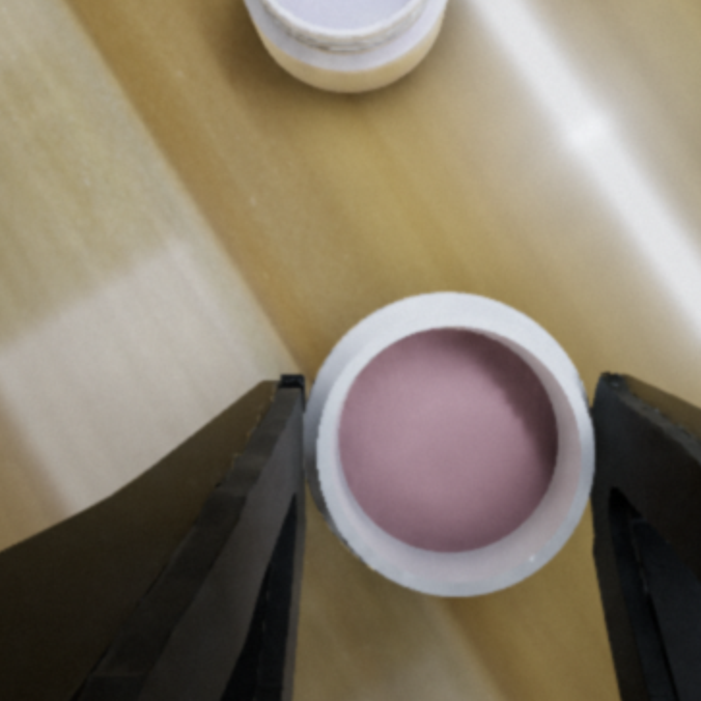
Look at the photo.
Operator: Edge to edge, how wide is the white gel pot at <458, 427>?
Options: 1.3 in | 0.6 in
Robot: 1.3 in
